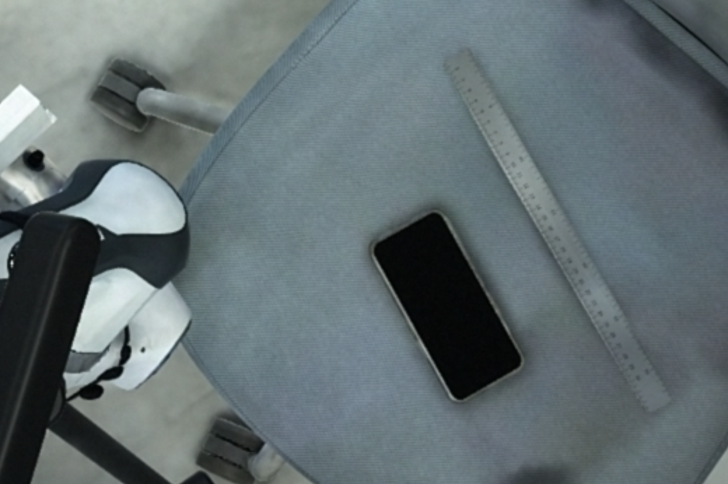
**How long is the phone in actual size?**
0.15 m.

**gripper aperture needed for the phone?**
0.07 m.

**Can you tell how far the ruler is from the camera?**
1.89 m.

